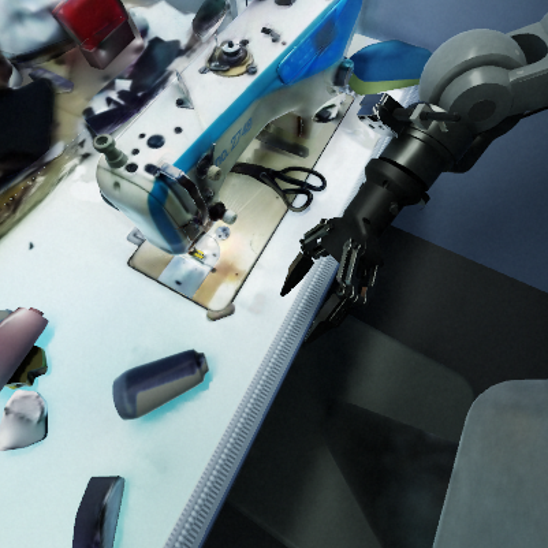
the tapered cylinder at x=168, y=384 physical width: 5.5 cm.
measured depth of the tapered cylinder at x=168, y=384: 38.5 cm.
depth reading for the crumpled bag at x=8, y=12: 65.8 cm.
